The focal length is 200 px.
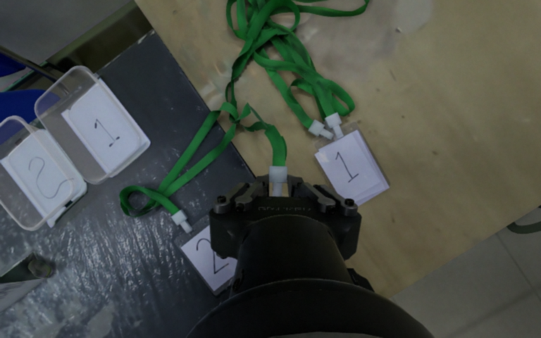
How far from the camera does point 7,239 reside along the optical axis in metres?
0.362

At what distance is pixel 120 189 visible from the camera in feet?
1.144

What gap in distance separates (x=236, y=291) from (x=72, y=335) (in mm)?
522

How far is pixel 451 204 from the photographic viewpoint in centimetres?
31.7

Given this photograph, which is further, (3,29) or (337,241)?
(3,29)

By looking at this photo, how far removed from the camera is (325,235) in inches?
3.35

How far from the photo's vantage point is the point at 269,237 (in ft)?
0.257

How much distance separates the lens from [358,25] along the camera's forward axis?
0.323 metres

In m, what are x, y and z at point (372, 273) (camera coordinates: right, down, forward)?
(0.168, 0.172, 0.325)

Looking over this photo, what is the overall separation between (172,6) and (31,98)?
0.698m

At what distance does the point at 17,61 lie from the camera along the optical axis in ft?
1.934

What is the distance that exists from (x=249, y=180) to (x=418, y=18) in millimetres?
378

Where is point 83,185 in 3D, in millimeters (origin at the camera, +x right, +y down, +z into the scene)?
(-332, 29, 351)

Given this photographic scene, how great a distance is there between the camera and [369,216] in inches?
12.78

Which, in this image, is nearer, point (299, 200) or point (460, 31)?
point (299, 200)

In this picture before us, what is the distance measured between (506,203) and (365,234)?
22.3cm

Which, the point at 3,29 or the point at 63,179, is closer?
the point at 63,179
